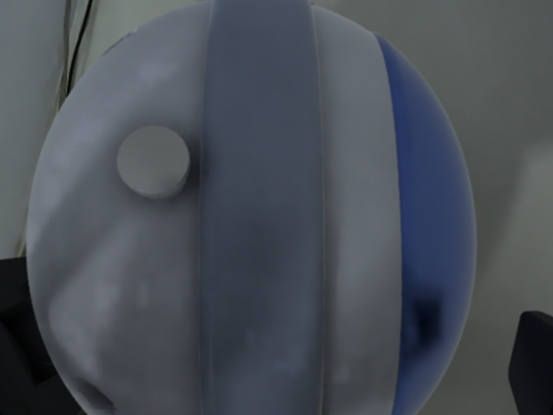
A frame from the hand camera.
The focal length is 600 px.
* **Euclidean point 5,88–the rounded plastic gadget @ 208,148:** 0.62 m
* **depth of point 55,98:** 0.65 m
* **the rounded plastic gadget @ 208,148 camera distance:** 0.08 m
